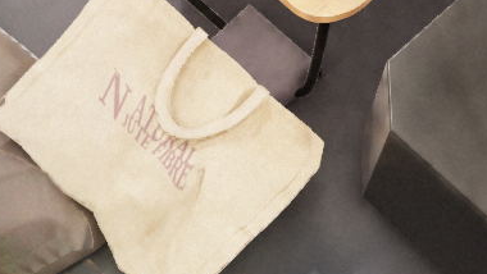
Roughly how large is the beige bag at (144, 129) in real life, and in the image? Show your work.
Real span: about 35.0 cm
Edge pixels: (56, 41), (253, 238)
Span in the image = sqrt((253 - 56)^2 + (238 - 41)^2) = 279 px
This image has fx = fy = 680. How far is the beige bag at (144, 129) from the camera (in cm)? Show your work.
Depth = focal length * real span / span in the image = 680 * 35.0 / 279 = 85.3 cm
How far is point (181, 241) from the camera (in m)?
0.855
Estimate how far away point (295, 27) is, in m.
1.072
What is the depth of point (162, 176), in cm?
87.2
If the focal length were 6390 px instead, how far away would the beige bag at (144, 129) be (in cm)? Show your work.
Depth = focal length * real span / span in the image = 6390 * 35.0 / 279 = 801.6 cm
